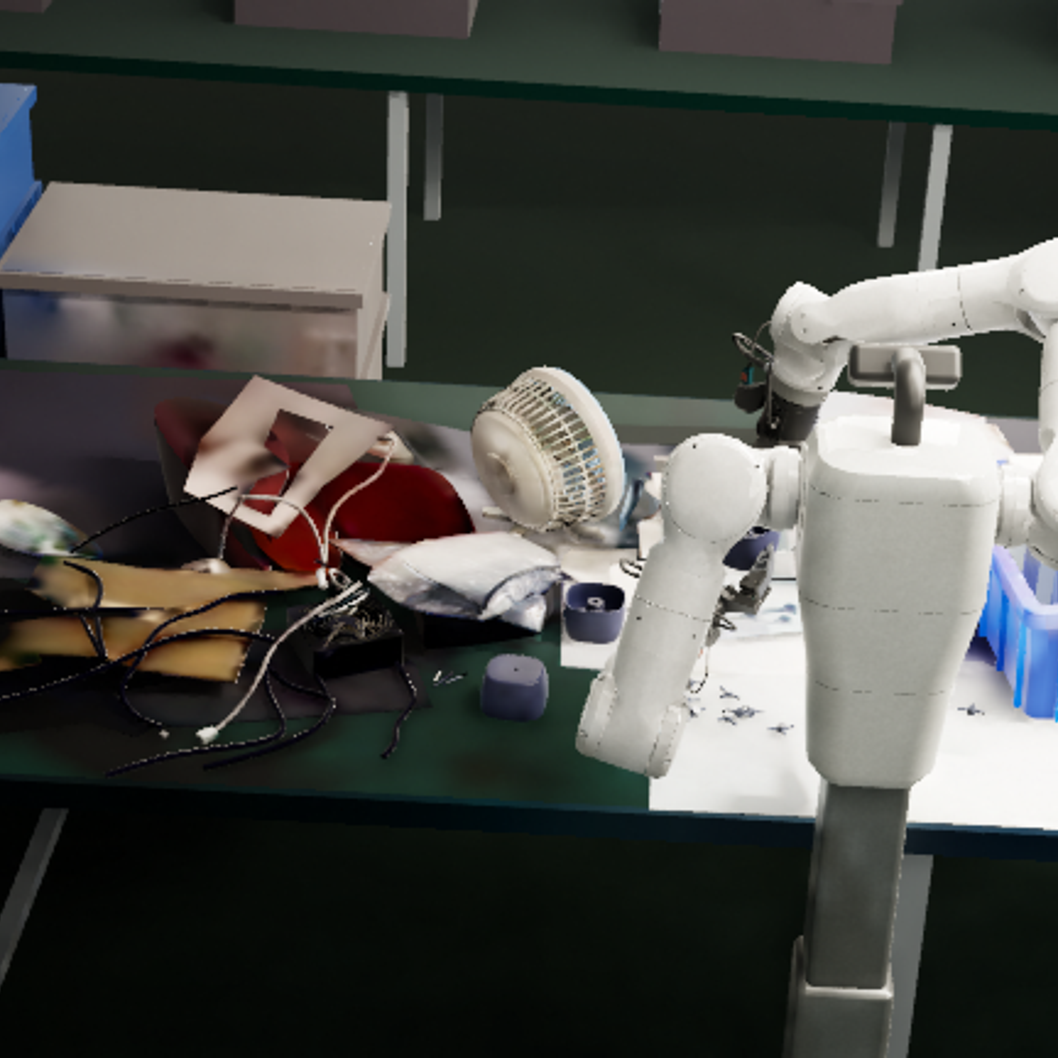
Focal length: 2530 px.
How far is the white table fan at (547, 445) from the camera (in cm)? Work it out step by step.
Real size ≈ 24.1 cm
Edges: (547, 367), (547, 531)
Size in pixels = 531 − 367 = 164 px
Distance = focal length × real size / size in pixels = 2530 × 24.1 / 164 = 371.8 cm
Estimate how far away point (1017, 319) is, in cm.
300.5
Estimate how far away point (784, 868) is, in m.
4.37
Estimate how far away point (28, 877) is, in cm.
392.8
